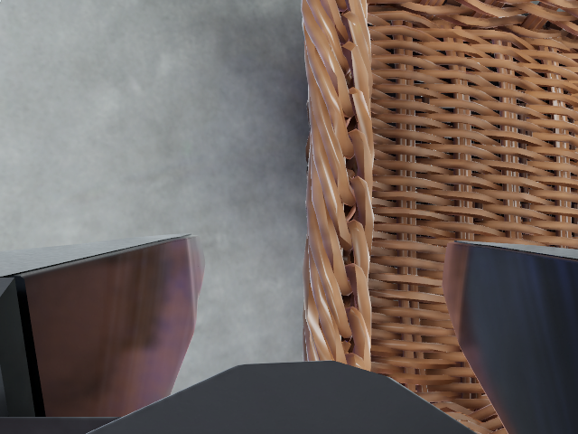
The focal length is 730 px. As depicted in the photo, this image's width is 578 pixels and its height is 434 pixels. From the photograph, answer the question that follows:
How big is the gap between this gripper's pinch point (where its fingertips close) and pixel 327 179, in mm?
29

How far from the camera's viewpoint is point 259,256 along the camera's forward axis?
8.60 inches

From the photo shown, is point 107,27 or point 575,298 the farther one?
point 107,27

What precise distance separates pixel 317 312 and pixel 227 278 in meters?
0.062

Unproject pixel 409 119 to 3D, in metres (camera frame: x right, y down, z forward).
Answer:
(0.038, -0.030, 0.229)

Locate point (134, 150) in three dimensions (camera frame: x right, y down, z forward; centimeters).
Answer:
(-4.4, -1.9, 20.6)

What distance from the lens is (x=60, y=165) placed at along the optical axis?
0.647ft

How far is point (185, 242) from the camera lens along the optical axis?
0.114 meters

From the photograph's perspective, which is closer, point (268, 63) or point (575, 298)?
point (575, 298)

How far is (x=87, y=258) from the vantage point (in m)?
0.077

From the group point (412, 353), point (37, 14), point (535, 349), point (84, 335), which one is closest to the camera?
point (84, 335)

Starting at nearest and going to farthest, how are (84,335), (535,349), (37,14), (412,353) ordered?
1. (84,335)
2. (535,349)
3. (37,14)
4. (412,353)

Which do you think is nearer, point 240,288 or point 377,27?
point 240,288

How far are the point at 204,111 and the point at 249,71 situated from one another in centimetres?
2.0

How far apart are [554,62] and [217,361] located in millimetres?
161

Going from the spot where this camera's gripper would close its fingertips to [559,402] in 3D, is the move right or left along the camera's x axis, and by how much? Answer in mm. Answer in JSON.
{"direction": "right", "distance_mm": 27}

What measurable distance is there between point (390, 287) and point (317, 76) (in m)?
0.085

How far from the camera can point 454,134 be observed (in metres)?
0.237

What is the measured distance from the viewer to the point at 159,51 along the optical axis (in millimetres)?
214

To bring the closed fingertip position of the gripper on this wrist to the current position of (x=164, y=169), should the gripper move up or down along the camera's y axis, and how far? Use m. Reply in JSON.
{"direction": "up", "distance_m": 0.020}

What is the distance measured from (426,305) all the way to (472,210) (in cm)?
3.4

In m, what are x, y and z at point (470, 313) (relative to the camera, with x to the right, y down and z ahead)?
(0.029, 0.015, 0.115)

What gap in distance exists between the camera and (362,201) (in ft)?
0.523

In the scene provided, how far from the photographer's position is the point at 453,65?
0.800 ft

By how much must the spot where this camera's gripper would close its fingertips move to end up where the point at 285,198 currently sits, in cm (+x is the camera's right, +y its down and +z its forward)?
(-0.7, -1.2, 9.1)

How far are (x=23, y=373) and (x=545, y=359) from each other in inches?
2.51

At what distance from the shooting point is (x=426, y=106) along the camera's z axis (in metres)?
0.234
